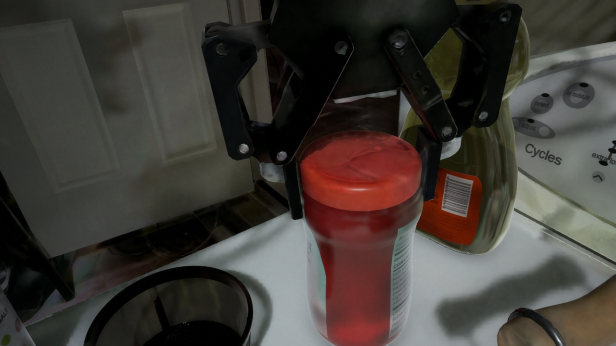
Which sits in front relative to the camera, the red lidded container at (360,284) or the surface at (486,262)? red lidded container at (360,284)
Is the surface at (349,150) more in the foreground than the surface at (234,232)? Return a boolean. True
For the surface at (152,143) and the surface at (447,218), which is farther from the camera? surface at (152,143)
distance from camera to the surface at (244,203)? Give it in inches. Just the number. 67.4
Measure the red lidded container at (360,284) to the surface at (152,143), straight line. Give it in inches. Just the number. 54.9
